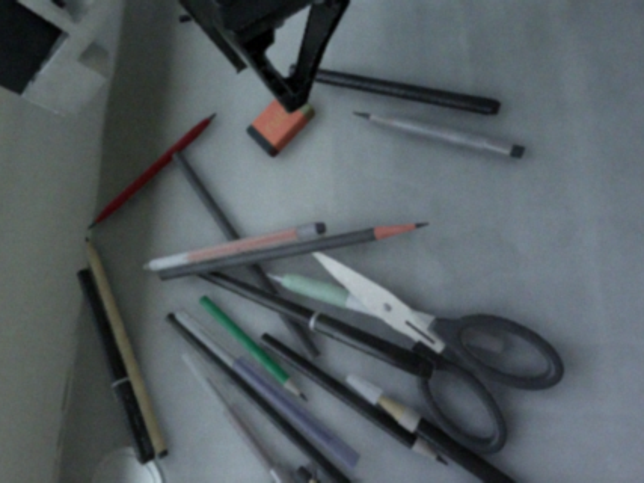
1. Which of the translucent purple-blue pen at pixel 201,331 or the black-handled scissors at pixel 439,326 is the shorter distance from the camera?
black-handled scissors
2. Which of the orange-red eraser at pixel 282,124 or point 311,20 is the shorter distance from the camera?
point 311,20
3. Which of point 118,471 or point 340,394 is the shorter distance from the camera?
point 340,394
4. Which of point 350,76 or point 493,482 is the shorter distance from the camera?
point 493,482
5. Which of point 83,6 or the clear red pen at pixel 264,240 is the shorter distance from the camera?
point 83,6
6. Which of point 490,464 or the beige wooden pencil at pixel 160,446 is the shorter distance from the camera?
point 490,464
